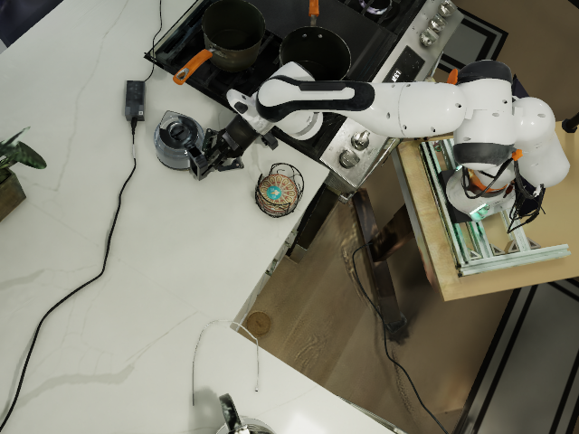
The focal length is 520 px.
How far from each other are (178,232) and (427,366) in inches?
53.82

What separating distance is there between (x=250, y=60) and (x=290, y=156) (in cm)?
28.8

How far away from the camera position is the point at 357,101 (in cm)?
100.8

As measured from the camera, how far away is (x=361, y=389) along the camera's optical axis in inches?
83.26

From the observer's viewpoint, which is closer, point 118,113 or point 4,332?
point 4,332

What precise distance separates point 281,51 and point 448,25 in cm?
65.2

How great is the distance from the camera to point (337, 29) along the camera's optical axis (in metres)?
1.56

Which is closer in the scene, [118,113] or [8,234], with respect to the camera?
[8,234]

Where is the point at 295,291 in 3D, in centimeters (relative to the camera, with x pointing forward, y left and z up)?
(222.1, -2.5, -32.0)

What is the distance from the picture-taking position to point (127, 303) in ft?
4.01

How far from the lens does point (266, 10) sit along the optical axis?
5.074 feet

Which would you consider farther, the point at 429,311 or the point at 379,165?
the point at 379,165

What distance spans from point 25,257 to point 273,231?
0.60m

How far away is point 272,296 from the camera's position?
2202mm

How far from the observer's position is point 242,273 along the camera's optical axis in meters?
1.28

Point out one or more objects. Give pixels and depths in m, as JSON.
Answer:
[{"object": "dark pot", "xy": [240, 27], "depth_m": 1.484}, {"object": "brown round disc", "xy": [256, 328], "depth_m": 2.131}, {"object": "glass coffee pot", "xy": [181, 136], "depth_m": 1.280}, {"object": "cast iron grate", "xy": [223, 96], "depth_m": 1.428}, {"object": "potted green plant", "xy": [14, 196], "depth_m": 1.219}]

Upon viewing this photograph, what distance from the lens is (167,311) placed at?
4.029 feet

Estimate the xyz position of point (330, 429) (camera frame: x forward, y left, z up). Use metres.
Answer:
(1.184, -0.094, -0.485)
